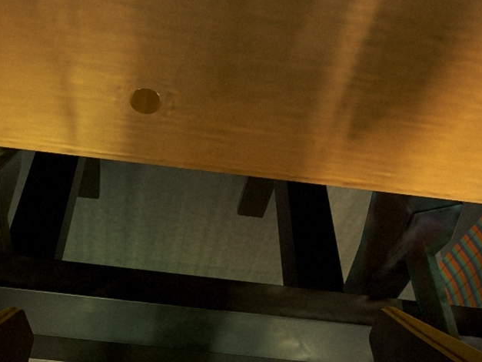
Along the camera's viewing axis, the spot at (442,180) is 6 inches out.
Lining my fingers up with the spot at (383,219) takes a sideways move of 4 inches right.
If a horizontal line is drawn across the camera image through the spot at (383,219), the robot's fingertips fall below it.
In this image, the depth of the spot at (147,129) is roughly 6 inches.
